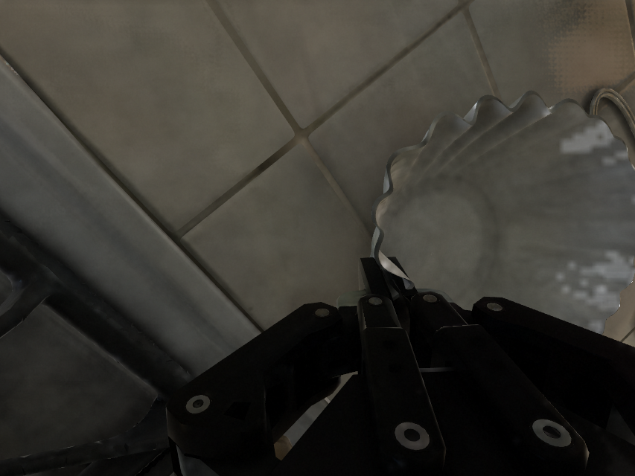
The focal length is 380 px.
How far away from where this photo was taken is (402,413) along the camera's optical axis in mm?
75

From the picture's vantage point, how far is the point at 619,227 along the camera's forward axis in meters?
0.182

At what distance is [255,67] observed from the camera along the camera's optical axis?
175mm

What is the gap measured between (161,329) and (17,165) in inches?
3.92

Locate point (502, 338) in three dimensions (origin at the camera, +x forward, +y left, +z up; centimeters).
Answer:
(11.8, -5.6, -3.0)

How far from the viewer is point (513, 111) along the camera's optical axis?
137 mm

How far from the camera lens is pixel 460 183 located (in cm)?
20.1

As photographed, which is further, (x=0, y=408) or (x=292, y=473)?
(x=0, y=408)

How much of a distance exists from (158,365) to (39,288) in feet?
0.223

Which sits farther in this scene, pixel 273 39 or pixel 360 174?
pixel 360 174

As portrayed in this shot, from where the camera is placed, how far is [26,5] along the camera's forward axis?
0.138m

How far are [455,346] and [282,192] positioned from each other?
124 mm

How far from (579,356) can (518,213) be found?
0.120 meters

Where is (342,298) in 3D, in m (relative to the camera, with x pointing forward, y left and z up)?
(0.138, -0.009, -0.022)

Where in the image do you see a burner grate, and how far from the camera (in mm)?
[28, 292], 154 mm

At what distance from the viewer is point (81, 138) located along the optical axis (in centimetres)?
15.7

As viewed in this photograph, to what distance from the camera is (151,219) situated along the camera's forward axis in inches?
6.97

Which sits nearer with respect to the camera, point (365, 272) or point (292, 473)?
point (292, 473)
